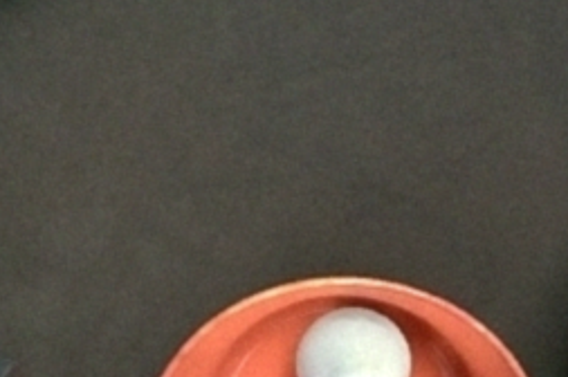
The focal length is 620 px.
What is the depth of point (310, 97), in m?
0.214
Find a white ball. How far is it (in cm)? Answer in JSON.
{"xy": [364, 355], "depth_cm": 17.0}
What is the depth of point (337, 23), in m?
0.217
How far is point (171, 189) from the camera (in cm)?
20.8
